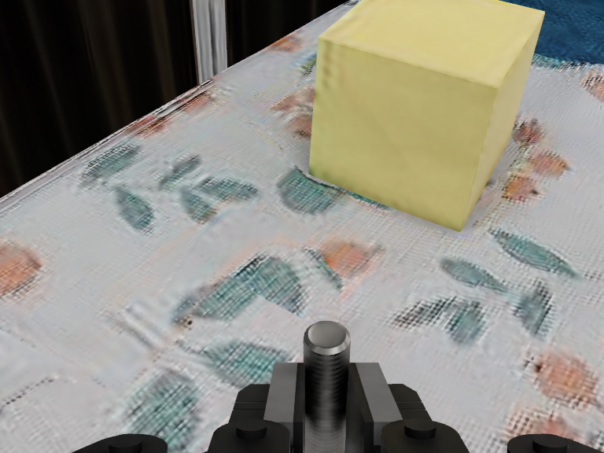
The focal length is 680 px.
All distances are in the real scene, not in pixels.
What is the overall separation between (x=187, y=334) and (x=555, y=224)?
0.155 meters

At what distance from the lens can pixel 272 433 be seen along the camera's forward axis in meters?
0.105

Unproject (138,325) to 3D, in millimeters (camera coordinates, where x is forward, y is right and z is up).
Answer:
(232, -56, -34)

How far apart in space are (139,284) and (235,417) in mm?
130

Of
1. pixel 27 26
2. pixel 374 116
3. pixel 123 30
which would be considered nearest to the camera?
pixel 374 116

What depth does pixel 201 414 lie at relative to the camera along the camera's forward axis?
20.9 centimetres

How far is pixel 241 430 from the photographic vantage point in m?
0.102

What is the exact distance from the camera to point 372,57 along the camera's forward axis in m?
0.246

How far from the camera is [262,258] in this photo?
25.8cm

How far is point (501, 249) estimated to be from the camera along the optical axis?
10.45 inches

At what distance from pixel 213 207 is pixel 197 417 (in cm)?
9.6

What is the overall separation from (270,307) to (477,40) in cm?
12.6

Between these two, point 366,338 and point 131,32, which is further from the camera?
point 131,32

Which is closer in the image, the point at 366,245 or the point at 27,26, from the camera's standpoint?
the point at 366,245

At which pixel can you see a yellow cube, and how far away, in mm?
(411, 135), 257 mm

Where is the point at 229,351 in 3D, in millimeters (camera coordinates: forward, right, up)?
(227, -24, -42)

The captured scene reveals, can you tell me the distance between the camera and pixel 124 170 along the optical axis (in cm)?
29.2

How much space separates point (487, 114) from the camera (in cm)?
23.7
